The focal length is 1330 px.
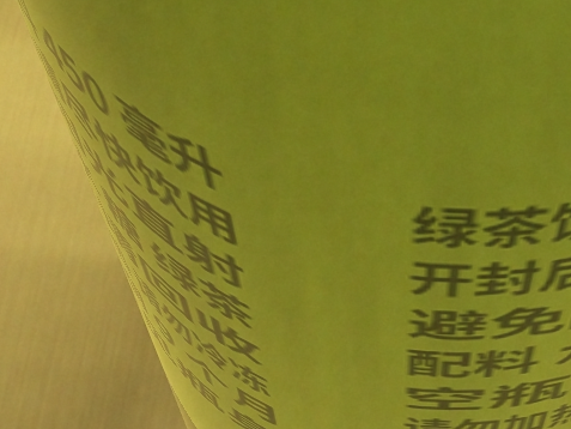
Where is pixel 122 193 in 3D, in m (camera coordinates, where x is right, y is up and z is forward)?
(-0.011, 0.001, 0.091)

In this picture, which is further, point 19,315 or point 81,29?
point 19,315

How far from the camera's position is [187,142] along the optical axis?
74 millimetres

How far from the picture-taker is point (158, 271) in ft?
0.324

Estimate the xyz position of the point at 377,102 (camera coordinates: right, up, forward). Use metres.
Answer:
(0.004, 0.005, 0.062)

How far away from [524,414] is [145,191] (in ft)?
0.114

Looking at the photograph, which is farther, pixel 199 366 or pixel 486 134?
pixel 199 366

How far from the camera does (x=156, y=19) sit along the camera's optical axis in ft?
0.210

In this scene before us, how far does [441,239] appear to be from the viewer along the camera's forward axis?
7.4 centimetres

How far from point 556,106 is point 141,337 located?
181 mm

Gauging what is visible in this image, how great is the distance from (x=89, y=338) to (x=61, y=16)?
16.9 centimetres

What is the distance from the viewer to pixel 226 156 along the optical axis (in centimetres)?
7.3

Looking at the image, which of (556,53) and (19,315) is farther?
(19,315)

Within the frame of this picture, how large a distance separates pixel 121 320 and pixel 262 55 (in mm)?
180

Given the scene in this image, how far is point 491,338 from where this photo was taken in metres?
0.086

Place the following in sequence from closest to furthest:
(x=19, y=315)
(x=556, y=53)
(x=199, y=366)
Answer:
(x=556, y=53) → (x=199, y=366) → (x=19, y=315)

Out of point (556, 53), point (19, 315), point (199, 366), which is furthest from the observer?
point (19, 315)

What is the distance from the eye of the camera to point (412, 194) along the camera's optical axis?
0.070 metres

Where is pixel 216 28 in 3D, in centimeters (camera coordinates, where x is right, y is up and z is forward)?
(-0.3, 0.9, 6.2)

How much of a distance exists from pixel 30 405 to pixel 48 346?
0.036 feet

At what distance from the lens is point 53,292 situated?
0.792 ft

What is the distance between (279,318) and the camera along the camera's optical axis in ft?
0.296
